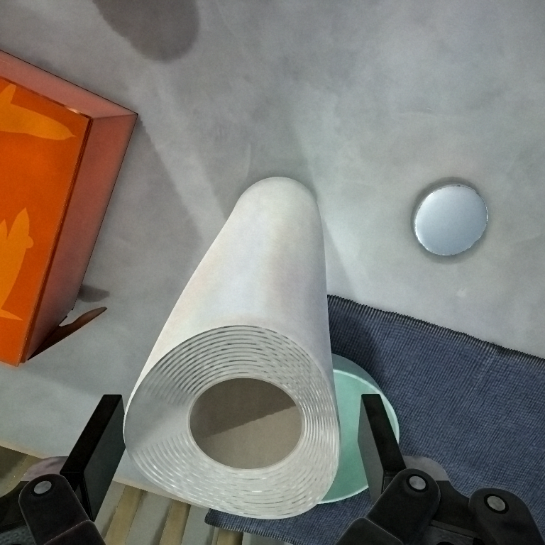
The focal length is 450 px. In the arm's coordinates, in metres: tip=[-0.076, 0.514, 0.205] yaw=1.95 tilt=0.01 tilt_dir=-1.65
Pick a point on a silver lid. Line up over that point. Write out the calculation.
Silver lid: pixel (431, 223)
Going straight down, the gripper lands at: (263, 228)
Gap right in the picture ~ 0.146 m
Gap up in the picture ~ 0.010 m
Picture right, in the arm's axes = (cos(yaw), sin(yaw)) = (cos(1.95), sin(1.95)) = (-0.370, 0.929)
Picture up, in the arm's axes = (-sin(yaw), cos(yaw)) = (-0.929, -0.370)
Move = gap right * picture right + gap up * picture up = 0.146 * (-0.370, 0.929) + 0.010 * (-0.929, -0.370) = (-0.063, 0.132) m
Goal = tip + move = (-0.076, 0.514) + (-0.063, 0.132) = (-0.139, 0.646) m
Distance to move = sqrt((-0.063)**2 + 0.132**2) = 0.146 m
Already lined up (within 0.02 m)? 0.146 >= 0.02, so no
